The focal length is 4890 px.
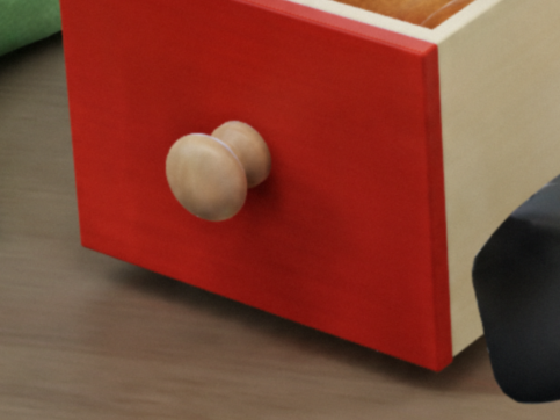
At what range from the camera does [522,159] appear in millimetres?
1210

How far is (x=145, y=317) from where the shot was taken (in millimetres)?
1253

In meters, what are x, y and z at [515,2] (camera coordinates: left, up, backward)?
(-0.057, 0.050, -1.189)

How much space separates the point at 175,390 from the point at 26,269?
7.5 centimetres

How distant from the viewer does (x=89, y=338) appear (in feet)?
4.09

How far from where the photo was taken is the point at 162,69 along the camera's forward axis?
1218 mm

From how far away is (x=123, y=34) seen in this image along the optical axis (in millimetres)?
1221

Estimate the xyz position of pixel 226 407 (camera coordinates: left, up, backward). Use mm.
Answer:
(13, -49, -1213)

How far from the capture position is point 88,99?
4.066 ft

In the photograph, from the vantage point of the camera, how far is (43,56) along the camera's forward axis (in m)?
1.38

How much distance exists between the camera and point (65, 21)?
1.23 metres

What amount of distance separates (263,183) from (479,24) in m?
0.07

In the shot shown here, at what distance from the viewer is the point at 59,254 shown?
128.4 centimetres

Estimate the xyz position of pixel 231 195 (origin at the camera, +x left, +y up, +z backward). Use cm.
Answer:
(1.2, 0.4, -119.5)
